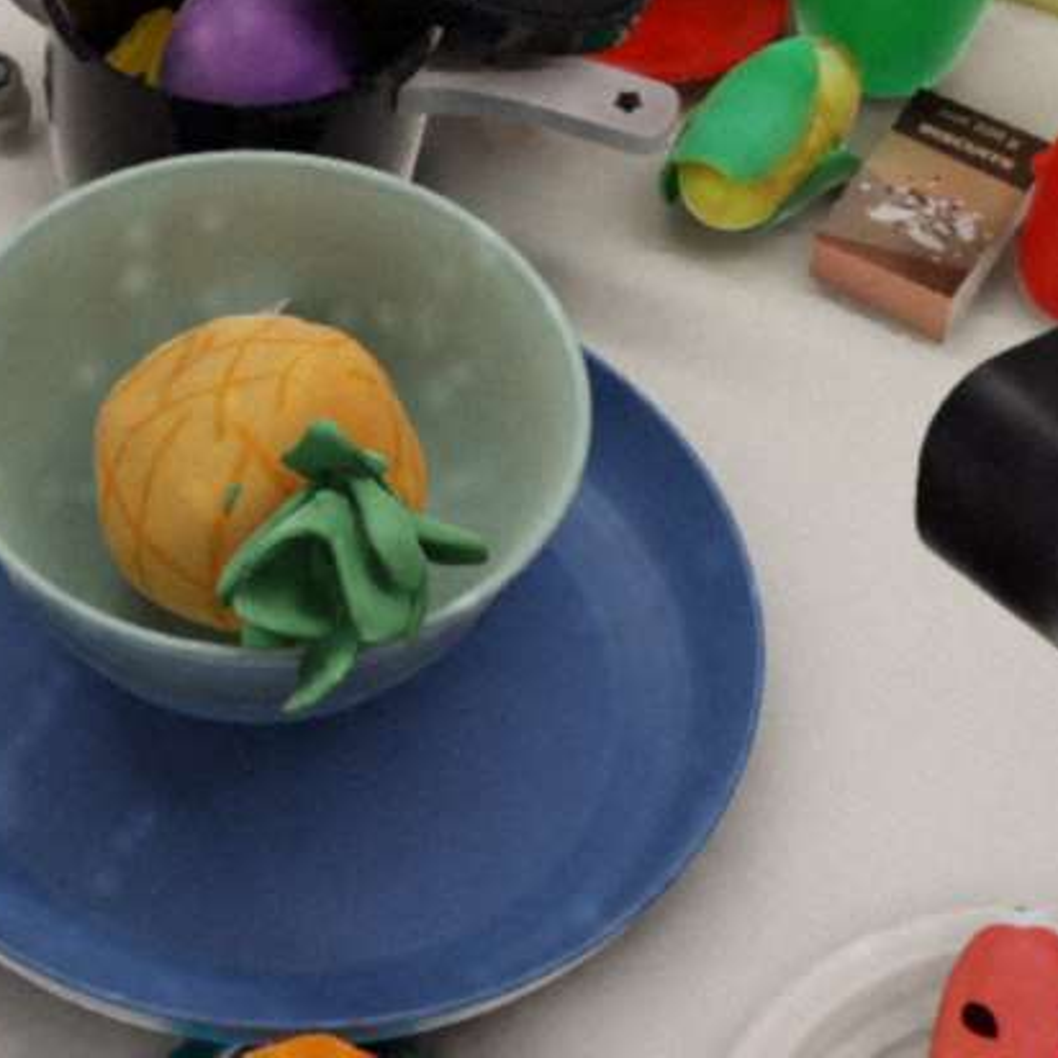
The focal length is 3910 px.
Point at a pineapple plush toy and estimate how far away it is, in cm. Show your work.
Location: (276, 517)
Edges: (133, 586), (409, 424)
Apparent size = √((409 − 133)² + (586 − 424)²) = 320 px
Physical size ≈ 8.2 cm
Distance = focal length × physical size ÷ apparent size = 3910 × 8.2 ÷ 320 = 100.2 cm
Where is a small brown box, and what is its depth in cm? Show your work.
Location: (892, 240)
Edges: (863, 167), (1000, 254)
Apparent size = √((1000 − 863)² + (254 − 167)²) = 162 px
Physical size ≈ 4.8 cm
Distance = focal length × physical size ÷ apparent size = 3910 × 4.8 ÷ 162 = 115.9 cm
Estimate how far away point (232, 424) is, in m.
0.973
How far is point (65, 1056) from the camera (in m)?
0.968
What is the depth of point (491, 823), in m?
1.016
